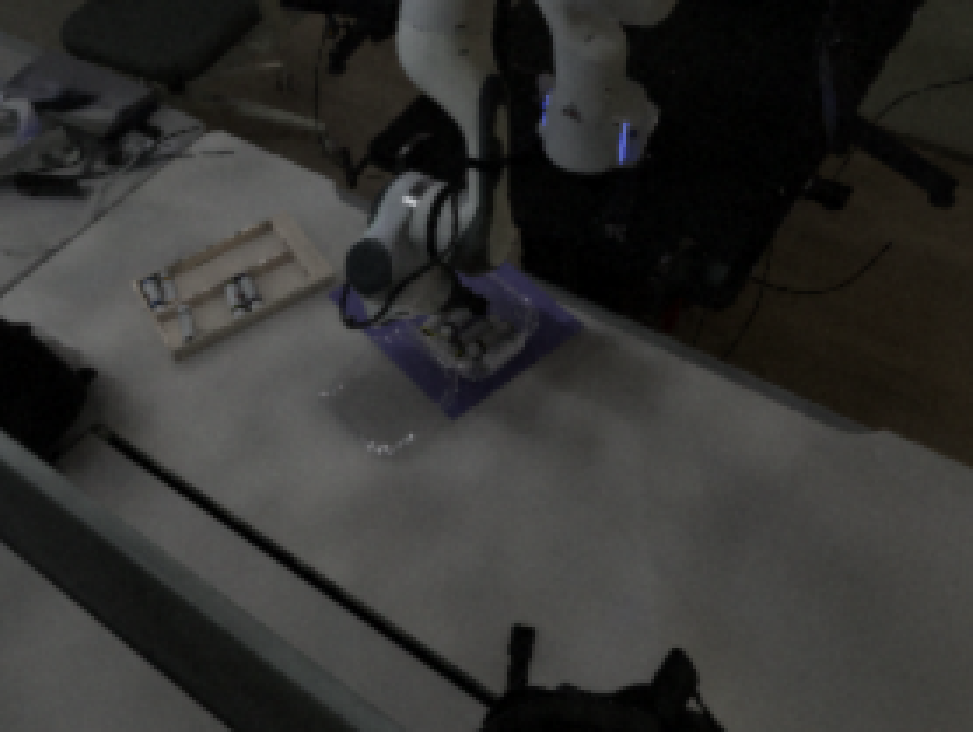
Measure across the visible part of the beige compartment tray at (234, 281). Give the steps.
True size ≈ 28.0 cm
Edge pixels: (154, 322), (311, 244)
Size in pixels = √((311 - 154)² + (322 - 244)²) = 175 px
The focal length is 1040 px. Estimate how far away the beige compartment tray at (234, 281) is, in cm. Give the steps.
Distance from the camera = focal length · true size / size in pixels = 1040 · 28.0 / 175 = 166.4 cm
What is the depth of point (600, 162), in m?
1.698
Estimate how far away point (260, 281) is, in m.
1.716
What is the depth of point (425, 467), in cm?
144.3
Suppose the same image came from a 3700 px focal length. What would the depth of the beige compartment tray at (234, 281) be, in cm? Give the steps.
Distance from the camera = focal length · true size / size in pixels = 3700 · 28.0 / 175 = 592.0 cm
